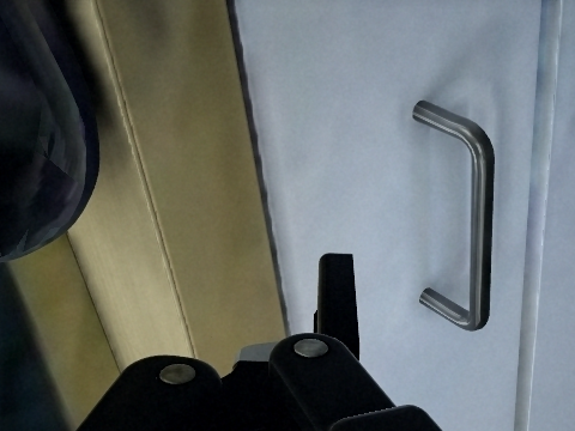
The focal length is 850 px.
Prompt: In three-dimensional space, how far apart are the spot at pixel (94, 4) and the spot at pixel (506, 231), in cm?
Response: About 25.7 centimeters apart.

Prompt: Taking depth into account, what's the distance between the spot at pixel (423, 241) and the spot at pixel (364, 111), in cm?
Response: Roughly 8.3 centimeters in a straight line.

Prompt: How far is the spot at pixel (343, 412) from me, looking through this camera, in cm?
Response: The camera is 10.6 centimeters from the spot at pixel (343, 412).

